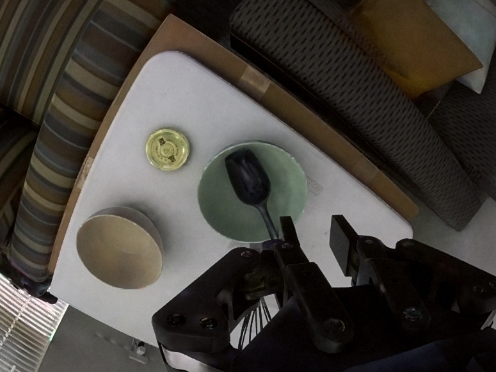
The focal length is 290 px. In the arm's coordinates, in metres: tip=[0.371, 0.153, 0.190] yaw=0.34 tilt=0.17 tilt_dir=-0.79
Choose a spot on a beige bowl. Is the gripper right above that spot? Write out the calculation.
Beige bowl: at (124, 251)
Spot straight below the gripper: (263, 130)
Offset right in the image ≈ -0.254 m
Offset up in the image ≈ -0.203 m
Image right, in the arm's axes = (cos(yaw), sin(yaw)) = (cos(0.34), sin(0.34)) = (0.943, 0.333)
Image up, in the arm's axes = (-sin(yaw), cos(yaw)) = (-0.333, 0.943)
Move = offset right * image right + offset up * image up = -0.254 * (0.943, 0.333) + (-0.203) * (-0.333, 0.943) = (-0.172, -0.276) m
New position = tip + move = (0.371, 0.153) + (-0.172, -0.276) = (0.199, -0.123) m
Distance to move = sqrt((-0.172)^2 + (-0.276)^2) = 0.325 m
Lined up (within 0.02 m)? 0.325 >= 0.02, so no
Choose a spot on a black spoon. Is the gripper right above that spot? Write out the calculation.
Black spoon: at (240, 173)
Spot straight below the gripper: (263, 130)
Offset right in the image ≈ -0.036 m
Offset up in the image ≈ -0.060 m
Image right, in the arm's axes = (cos(yaw), sin(yaw)) = (cos(0.34), sin(0.34)) = (0.943, 0.333)
Image up, in the arm's axes = (-sin(yaw), cos(yaw)) = (-0.333, 0.943)
Move = offset right * image right + offset up * image up = -0.036 * (0.943, 0.333) + (-0.060) * (-0.333, 0.943) = (-0.014, -0.069) m
New position = tip + move = (0.371, 0.153) + (-0.014, -0.069) = (0.357, 0.084) m
Distance to move = sqrt((-0.014)^2 + (-0.069)^2) = 0.070 m
Lined up (within 0.02 m)? 0.070 >= 0.02, so no
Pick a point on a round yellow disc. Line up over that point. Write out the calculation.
Round yellow disc: at (173, 148)
Spot straight below the gripper: (263, 130)
Offset right in the image ≈ -0.134 m
Offset up in the image ≈ -0.018 m
Image right, in the arm's axes = (cos(yaw), sin(yaw)) = (cos(0.34), sin(0.34)) = (0.943, 0.333)
Image up, in the arm's axes = (-sin(yaw), cos(yaw)) = (-0.333, 0.943)
Move = offset right * image right + offset up * image up = -0.134 * (0.943, 0.333) + (-0.018) * (-0.333, 0.943) = (-0.120, -0.062) m
New position = tip + move = (0.371, 0.153) + (-0.120, -0.062) = (0.251, 0.091) m
Distance to move = sqrt((-0.120)^2 + (-0.062)^2) = 0.135 m
Lined up before the move (within 0.02 m)? 0.135 >= 0.02, so no
